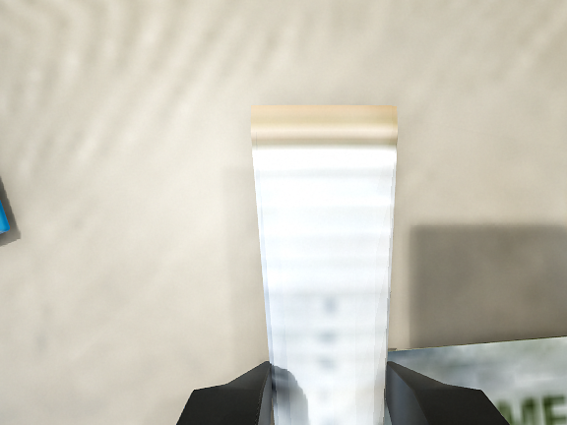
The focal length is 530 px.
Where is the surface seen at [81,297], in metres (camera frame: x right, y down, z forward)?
(-0.061, 0.026, 0.160)

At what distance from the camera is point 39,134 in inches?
6.39

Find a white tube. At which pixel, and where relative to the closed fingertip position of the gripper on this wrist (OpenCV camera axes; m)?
[337,372], offset (0.001, -0.004, -0.012)

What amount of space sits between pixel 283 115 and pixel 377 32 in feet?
0.18

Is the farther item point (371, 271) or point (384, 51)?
point (384, 51)

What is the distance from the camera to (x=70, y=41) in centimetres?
16.3

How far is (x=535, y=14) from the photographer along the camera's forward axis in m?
0.16

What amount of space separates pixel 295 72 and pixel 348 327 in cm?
8.2

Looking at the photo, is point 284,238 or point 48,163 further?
point 48,163

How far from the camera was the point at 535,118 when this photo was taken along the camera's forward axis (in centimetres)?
15.6

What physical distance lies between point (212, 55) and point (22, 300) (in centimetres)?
9.3

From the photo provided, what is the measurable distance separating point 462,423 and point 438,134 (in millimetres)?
98

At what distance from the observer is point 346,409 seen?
4.46 inches

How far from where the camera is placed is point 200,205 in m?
0.16

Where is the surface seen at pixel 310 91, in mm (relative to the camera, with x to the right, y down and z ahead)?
(8, -37, 159)

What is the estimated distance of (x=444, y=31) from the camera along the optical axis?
0.16m

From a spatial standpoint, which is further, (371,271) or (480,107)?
(480,107)

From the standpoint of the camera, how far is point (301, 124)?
0.12 meters
